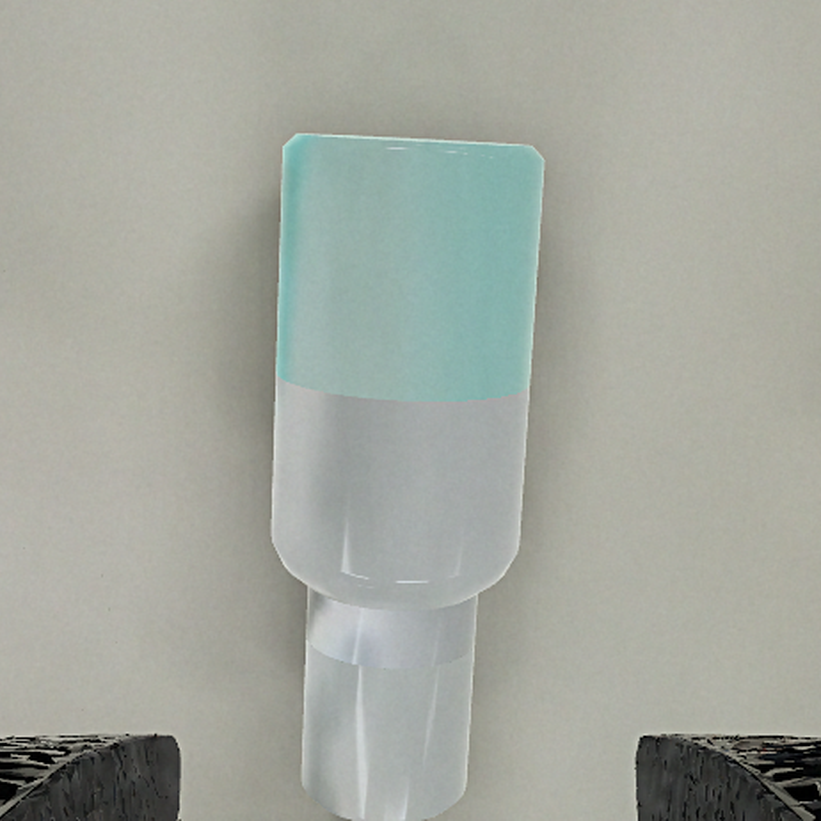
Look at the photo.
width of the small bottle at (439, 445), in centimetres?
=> About 3.8 centimetres, judging by the image.
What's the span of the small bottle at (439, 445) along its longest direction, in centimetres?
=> Around 7.9 centimetres, longest side.
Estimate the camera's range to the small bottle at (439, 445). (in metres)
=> I'd estimate 0.196 metres.
